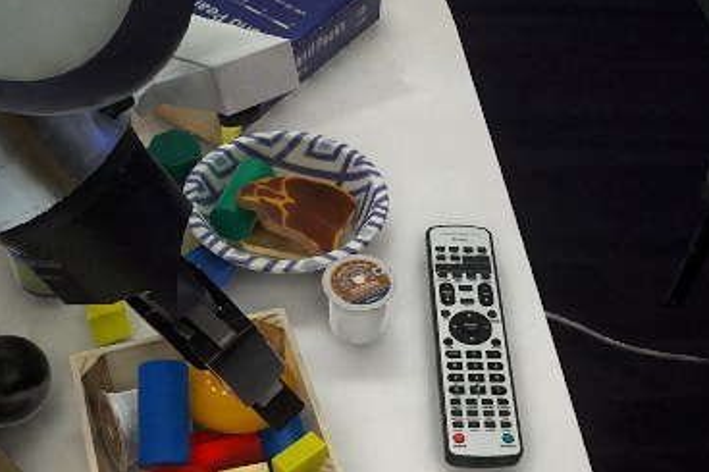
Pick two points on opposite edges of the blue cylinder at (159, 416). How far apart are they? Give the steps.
True size ≈ 3.0 cm
Endpoints: (137, 416), (190, 416)
Apparent size = 190 - 137 = 53 px
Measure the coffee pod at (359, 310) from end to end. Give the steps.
True size ≈ 6.1 cm
Endpoints: (359, 254), (359, 342)
Apparent size = 342 - 254 = 88 px
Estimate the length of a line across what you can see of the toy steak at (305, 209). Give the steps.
True size ≈ 7.2 cm
Endpoints: (257, 181), (342, 231)
Apparent size = √((342 - 257)² + (231 - 181)²) = 99 px
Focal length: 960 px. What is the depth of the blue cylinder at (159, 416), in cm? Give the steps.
Distance from the camera = focal length × true size / apparent size = 960 × 3.0 / 53 = 54.3 cm
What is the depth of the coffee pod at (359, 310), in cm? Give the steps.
Distance from the camera = focal length × true size / apparent size = 960 × 6.1 / 88 = 66.5 cm
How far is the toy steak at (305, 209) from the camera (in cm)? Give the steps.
Distance from the camera = focal length × true size / apparent size = 960 × 7.2 / 99 = 69.8 cm
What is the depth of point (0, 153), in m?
0.359
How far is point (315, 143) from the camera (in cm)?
75.1
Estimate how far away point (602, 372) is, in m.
1.639
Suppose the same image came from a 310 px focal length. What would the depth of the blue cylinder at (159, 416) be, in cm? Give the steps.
Distance from the camera = focal length × true size / apparent size = 310 × 3.0 / 53 = 17.5 cm
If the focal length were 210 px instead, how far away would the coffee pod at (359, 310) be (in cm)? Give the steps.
Distance from the camera = focal length × true size / apparent size = 210 × 6.1 / 88 = 14.6 cm
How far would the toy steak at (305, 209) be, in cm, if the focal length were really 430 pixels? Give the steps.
Distance from the camera = focal length × true size / apparent size = 430 × 7.2 / 99 = 31.3 cm
